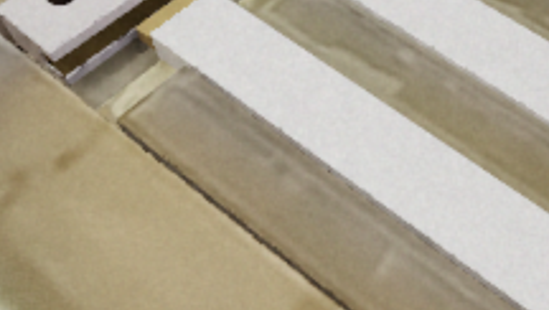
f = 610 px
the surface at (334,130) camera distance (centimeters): 14.8
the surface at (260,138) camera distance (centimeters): 15.1
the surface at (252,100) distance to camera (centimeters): 15.5
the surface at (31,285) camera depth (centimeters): 13.5
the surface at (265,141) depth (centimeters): 15.1
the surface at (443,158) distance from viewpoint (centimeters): 14.1
